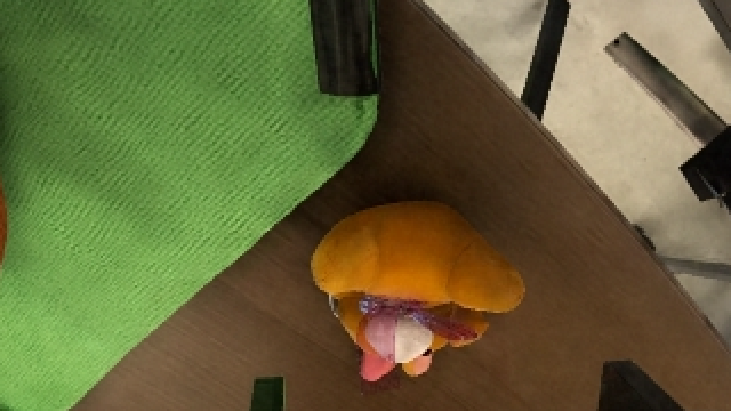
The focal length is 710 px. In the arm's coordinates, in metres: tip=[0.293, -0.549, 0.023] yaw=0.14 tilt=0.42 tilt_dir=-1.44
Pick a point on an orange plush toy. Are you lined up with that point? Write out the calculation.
Orange plush toy: at (416, 263)
Where the gripper would land: (420, 288)
Gap right in the image: about -0.001 m
Gap up in the image: about 0.008 m
Image right, in the arm's axes = (cos(yaw), sin(yaw)) = (cos(0.14), sin(0.14)) = (0.990, 0.140)
Image up, in the arm's axes = (-sin(yaw), cos(yaw)) = (-0.140, 0.990)
Move = gap right * image right + gap up * image up = -0.001 * (0.990, 0.140) + 0.008 * (-0.140, 0.990) = (-0.002, 0.008) m
New position = tip + move = (0.293, -0.549) + (-0.002, 0.008) = (0.291, -0.541) m
Distance to move = sqrt((-0.002)^2 + 0.008^2) = 0.008 m
Lined up (within 0.02 m)? 0.008 < 0.02, so yes
